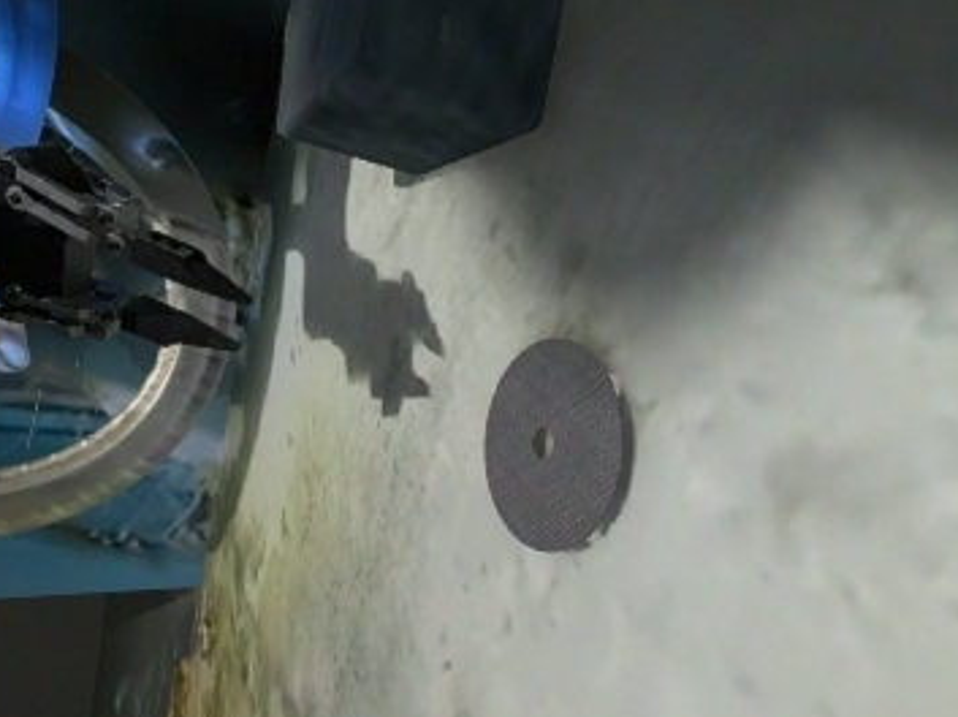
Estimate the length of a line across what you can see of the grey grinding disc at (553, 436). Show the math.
True span ≈ 10.5 cm
Opposite edges: (553, 337), (553, 554)
Span in pixels = 554 - 337 = 217 px
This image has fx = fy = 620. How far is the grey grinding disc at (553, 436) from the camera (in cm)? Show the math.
Distance = focal length * true span / span in pixels = 620 * 10.5 / 217 = 30.0 cm
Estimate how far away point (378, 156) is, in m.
0.437
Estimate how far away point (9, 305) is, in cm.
31.7
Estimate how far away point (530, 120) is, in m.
0.342
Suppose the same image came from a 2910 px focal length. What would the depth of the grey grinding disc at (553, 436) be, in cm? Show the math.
Distance = focal length * true span / span in pixels = 2910 * 10.5 / 217 = 140.8 cm
